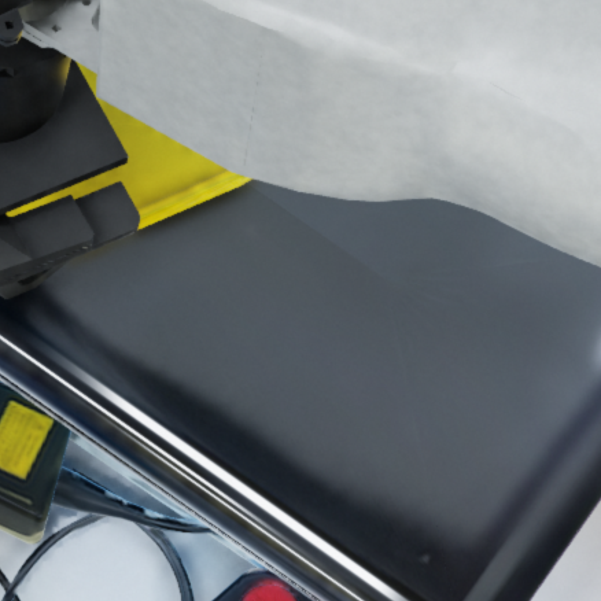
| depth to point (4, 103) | 1.28 meters. |
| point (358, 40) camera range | 1.14 meters. |
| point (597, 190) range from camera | 1.14 meters. |
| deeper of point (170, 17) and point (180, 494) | Point (180, 494). |
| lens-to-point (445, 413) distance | 1.41 meters. |
